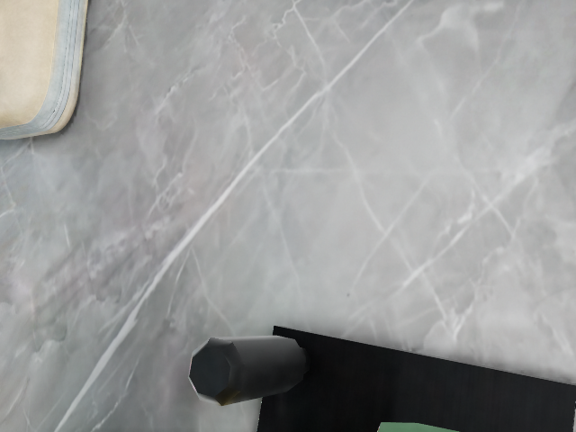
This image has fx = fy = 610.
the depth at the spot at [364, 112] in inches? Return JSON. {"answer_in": 10.8}
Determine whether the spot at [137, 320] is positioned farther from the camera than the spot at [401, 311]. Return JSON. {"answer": true}
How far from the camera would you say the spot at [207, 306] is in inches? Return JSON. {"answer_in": 11.6}
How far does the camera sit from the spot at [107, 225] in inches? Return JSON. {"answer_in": 12.9}
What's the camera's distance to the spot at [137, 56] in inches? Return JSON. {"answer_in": 13.4}
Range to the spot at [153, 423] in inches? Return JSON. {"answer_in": 11.6}
